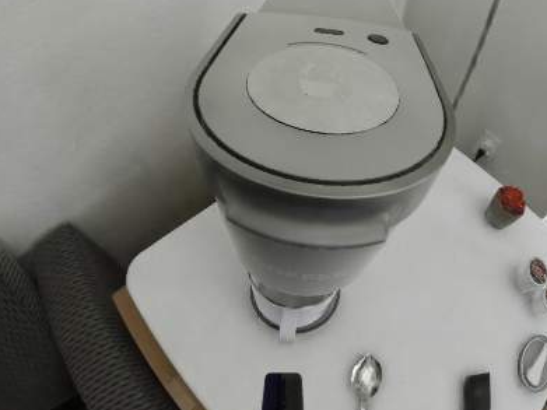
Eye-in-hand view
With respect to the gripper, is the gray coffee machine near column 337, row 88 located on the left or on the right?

Right

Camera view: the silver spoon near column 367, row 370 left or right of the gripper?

Right

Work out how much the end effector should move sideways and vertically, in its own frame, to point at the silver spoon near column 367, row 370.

Right by 98 mm; down by 176 mm

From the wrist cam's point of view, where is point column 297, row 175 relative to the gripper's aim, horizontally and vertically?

Right by 4 mm; up by 69 mm

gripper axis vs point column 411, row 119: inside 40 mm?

Nope

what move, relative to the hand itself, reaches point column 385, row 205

Right by 30 mm; up by 60 mm; forward by 11 mm

